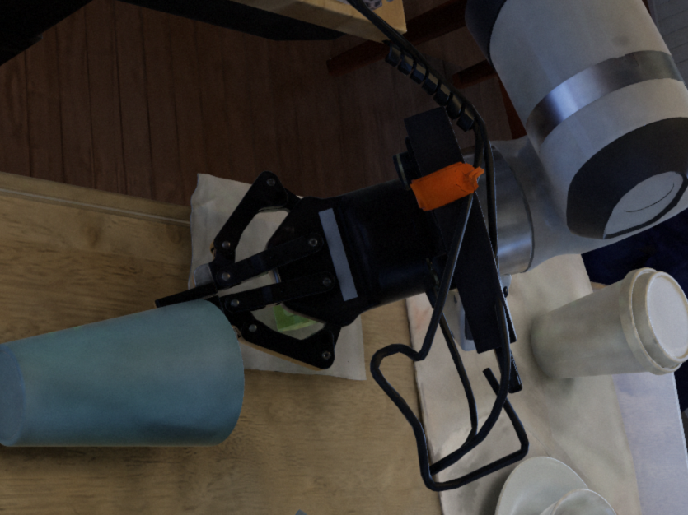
The distance from the camera to the white cup located at (592, 328) is 109.2 centimeters.
Looking at pixel (657, 129) and pixel (145, 0), the camera sits closer to pixel (657, 129).
Pixel (338, 85) lies at roughly 250.4 centimeters from the camera.
In this image, the depth of pixel (623, 266) is roughly 205.8 centimeters.
Pixel (379, 104) has a depth from the camera of 258.2 centimeters.
